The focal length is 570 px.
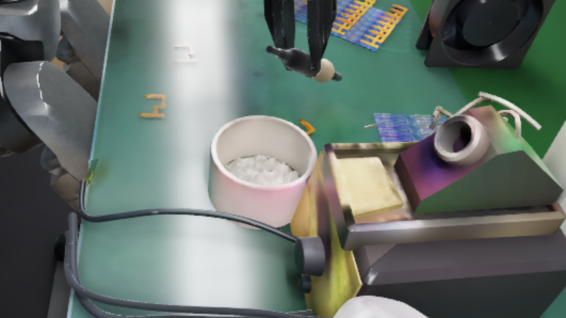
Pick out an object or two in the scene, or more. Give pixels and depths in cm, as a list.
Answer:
- dark grey cord [132, 303]: 38.2 cm
- electronic component [353, 28]: 70.7 cm
- yellow cleaning sponge [374, 185]: 36.9 cm
- soldering iron holder [492, 185]: 35.0 cm

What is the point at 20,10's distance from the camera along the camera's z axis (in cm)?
65.7

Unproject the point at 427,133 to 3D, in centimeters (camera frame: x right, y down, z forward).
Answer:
(14.8, -2.5, 57.9)

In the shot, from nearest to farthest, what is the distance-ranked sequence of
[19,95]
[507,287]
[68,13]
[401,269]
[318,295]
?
[401,269]
[507,287]
[318,295]
[19,95]
[68,13]

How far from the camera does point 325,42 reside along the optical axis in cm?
41.1

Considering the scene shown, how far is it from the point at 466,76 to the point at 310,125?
0.727 feet

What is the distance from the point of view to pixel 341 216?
1.146 ft

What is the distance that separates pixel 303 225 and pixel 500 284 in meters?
0.148

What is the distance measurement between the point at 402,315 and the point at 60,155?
50.1cm

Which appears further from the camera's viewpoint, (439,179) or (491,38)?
(491,38)

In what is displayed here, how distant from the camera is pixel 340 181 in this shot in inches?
14.33

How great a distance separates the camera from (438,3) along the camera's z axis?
0.634 metres

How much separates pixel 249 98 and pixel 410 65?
0.207m

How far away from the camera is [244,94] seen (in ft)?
1.935

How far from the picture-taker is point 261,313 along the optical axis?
0.366m

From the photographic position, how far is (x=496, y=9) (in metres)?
0.626

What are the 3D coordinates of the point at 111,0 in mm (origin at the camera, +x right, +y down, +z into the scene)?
(-613, -567, 2057)

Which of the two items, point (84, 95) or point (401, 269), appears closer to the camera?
point (401, 269)
